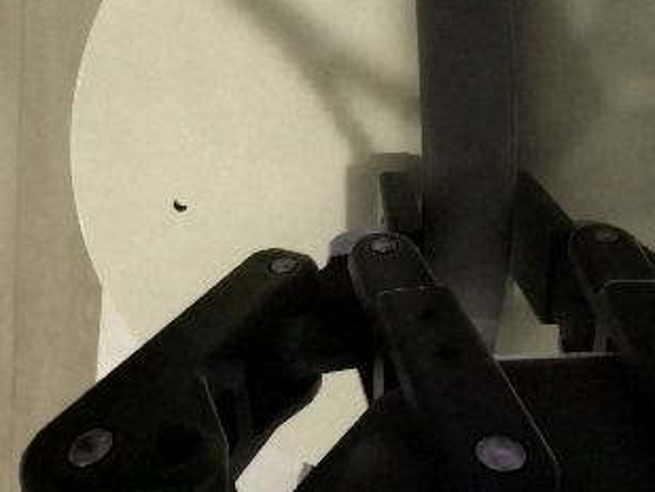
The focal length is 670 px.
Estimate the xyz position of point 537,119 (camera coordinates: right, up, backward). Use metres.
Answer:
(0.054, 0.033, -0.169)

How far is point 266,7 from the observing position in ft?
0.514

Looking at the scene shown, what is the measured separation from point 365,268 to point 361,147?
0.209 ft

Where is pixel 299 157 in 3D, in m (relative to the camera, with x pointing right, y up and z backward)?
(-0.007, 0.024, -0.175)

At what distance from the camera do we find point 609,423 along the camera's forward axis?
87 millimetres

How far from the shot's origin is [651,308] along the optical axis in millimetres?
97

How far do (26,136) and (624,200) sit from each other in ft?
4.472

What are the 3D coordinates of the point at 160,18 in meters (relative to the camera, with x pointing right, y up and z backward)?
(-0.041, 0.056, -0.158)

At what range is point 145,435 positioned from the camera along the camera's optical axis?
0.084 meters

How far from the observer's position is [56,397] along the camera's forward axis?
64.36 inches

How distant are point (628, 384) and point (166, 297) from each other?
134 millimetres

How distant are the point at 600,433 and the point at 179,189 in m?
0.125

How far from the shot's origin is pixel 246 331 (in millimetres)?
105

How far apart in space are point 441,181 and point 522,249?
0.024m

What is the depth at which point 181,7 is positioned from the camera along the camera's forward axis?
15.7cm

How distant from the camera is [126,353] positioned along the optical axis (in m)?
0.397

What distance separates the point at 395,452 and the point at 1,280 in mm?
1584

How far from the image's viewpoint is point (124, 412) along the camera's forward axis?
0.087m
